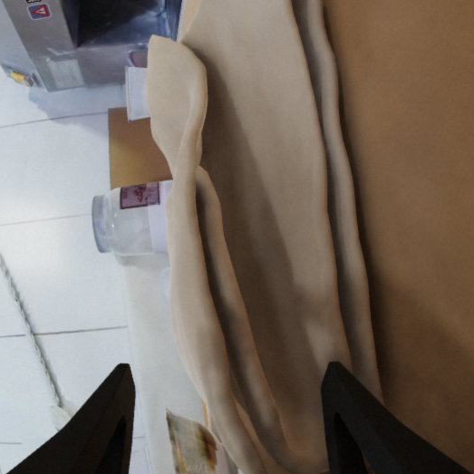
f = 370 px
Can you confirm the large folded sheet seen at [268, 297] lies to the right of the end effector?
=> Yep.
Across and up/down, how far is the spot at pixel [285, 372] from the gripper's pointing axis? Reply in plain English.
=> To center the spot at pixel [285, 372] on the tool axis, the gripper moves 2.6 centimeters to the right and 3.9 centimeters down.
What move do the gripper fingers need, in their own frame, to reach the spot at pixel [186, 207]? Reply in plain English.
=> 1.5 centimeters to the left, 3.0 centimeters up and 5.3 centimeters forward, gripper frame.
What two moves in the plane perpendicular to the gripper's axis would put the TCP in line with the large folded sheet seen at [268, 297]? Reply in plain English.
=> The in-plane displacement from the gripper axis to the large folded sheet seen at [268, 297] amounts to 1.9 centimeters to the right and 1.6 centimeters down.
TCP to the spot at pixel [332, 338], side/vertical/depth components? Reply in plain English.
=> 3.3 centimeters to the right, 0.4 centimeters up and 1.1 centimeters forward to get there.
